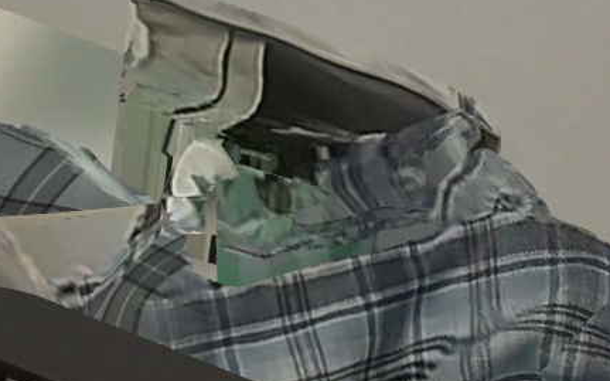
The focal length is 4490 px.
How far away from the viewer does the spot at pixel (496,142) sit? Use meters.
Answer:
2.43
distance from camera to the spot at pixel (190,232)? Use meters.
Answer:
2.41
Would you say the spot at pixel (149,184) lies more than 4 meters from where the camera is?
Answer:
No.
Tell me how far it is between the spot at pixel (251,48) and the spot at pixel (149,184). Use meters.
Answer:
0.11
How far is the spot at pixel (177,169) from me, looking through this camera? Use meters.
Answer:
2.38
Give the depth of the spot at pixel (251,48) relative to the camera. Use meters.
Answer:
2.44
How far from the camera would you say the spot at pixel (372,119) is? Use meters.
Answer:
2.43
